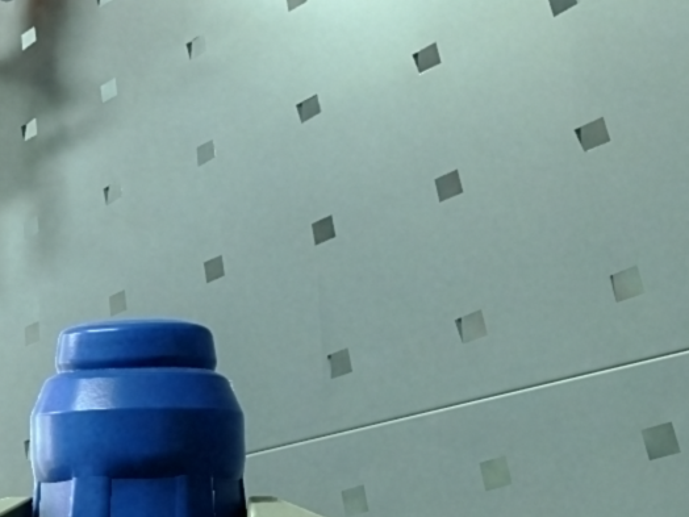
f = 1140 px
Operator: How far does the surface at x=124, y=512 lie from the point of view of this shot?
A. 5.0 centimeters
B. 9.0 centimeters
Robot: B.
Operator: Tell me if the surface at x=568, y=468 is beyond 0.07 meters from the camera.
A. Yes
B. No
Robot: A.
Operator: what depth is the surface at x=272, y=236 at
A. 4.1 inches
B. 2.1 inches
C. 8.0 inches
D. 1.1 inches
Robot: C.
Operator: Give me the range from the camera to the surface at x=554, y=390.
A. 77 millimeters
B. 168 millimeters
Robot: B.
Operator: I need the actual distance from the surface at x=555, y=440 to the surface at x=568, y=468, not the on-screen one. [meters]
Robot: 0.004 meters
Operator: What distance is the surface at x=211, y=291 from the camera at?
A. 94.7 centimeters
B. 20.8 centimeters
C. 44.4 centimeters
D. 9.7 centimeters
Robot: B.
